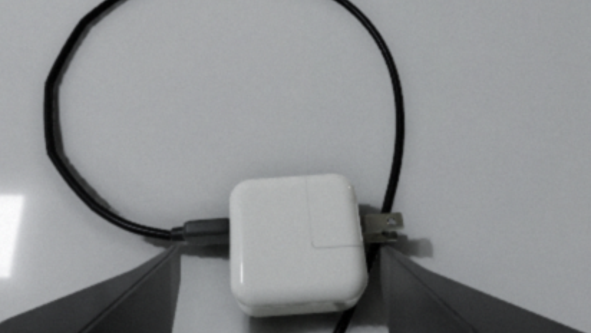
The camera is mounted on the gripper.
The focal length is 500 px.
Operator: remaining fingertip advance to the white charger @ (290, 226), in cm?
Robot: 0.9 centimetres
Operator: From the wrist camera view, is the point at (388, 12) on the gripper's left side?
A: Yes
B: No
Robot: B
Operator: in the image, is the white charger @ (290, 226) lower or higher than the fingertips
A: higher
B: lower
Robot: A
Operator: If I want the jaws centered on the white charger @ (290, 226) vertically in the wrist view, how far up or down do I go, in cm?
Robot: Up: 1.1 centimetres
